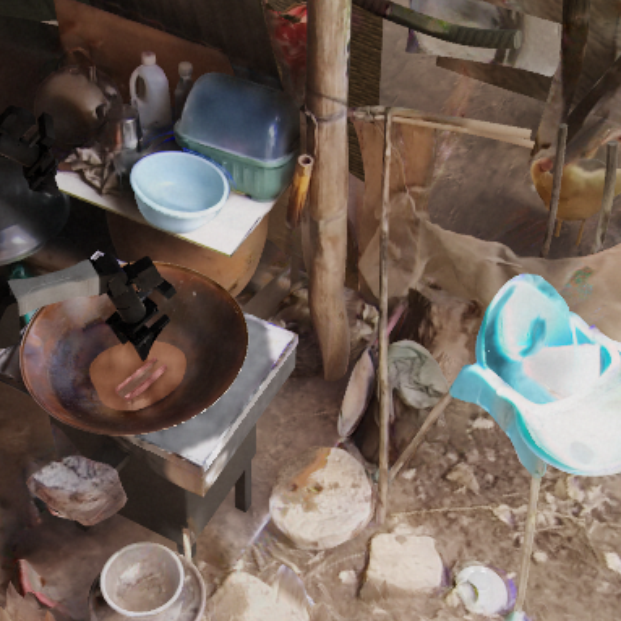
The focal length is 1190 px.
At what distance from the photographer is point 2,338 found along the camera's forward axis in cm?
246.0

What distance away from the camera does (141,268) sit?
8.461 ft

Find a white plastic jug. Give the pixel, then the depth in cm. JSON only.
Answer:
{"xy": [159, 115], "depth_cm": 335.9}

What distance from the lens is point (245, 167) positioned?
314.1cm

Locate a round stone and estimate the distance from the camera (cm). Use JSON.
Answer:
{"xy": [342, 488], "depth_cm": 342.9}

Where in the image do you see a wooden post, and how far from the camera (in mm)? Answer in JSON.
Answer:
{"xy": [334, 25], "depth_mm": 2739}

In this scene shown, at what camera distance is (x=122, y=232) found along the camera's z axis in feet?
10.826

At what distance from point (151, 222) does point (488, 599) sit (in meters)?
1.361

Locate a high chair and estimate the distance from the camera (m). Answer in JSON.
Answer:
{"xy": [548, 417], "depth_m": 2.936}

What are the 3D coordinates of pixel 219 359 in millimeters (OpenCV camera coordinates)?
(-214, 114, 2798)

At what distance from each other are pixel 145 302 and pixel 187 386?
244mm

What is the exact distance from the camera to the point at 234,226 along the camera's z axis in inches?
123.36

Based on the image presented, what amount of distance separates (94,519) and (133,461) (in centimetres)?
21.6

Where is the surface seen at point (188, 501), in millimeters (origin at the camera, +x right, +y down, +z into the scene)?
(-296, 465, 2913)

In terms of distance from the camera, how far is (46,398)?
2674 mm

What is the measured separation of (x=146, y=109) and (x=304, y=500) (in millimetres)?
1197

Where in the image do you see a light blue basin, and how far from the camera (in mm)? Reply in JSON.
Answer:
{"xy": [175, 193], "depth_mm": 3206}

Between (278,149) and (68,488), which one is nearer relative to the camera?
(68,488)

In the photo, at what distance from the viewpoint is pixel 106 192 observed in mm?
3168

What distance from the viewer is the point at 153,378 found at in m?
2.821

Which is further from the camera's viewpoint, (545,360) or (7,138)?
(545,360)

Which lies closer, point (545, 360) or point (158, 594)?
point (158, 594)
